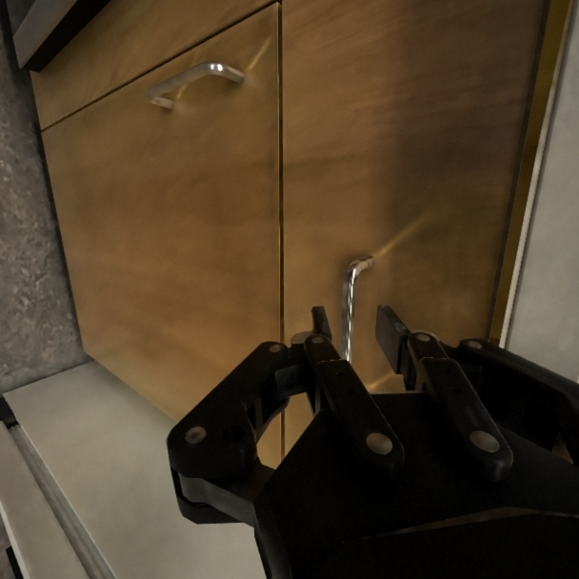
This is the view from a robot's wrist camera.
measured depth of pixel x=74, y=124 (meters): 0.44
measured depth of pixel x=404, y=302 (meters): 0.19
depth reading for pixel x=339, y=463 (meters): 0.07
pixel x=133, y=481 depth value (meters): 0.43
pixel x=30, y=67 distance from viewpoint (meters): 0.47
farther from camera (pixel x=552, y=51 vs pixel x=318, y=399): pixel x=552, y=51
